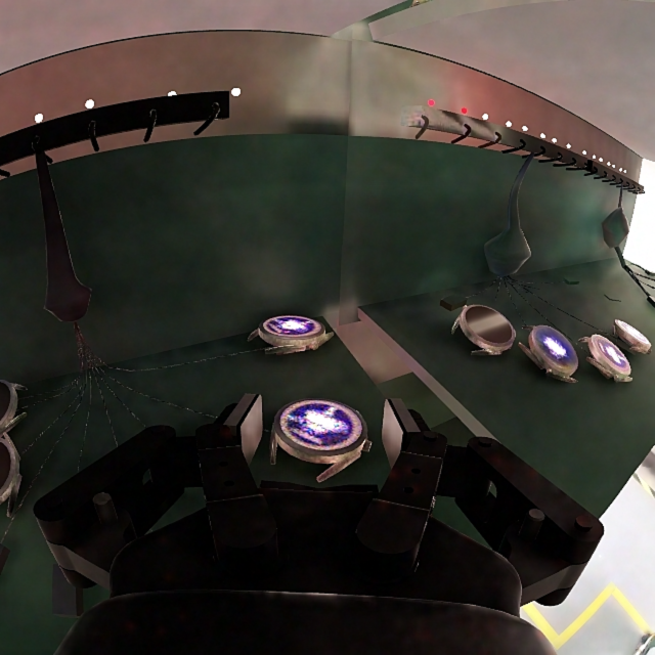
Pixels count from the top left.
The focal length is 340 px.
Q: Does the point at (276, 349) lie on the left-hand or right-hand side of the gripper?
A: left
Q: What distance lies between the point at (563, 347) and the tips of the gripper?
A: about 19.2 centimetres
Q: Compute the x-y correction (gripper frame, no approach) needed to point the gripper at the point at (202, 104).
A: left by 6.5 centimetres, up by 15.8 centimetres
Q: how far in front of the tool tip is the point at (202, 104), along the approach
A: about 2.0 centimetres
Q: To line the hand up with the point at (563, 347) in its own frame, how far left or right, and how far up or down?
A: right by 17.9 centimetres, up by 1.6 centimetres
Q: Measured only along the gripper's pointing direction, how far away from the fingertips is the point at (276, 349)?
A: about 6.4 centimetres
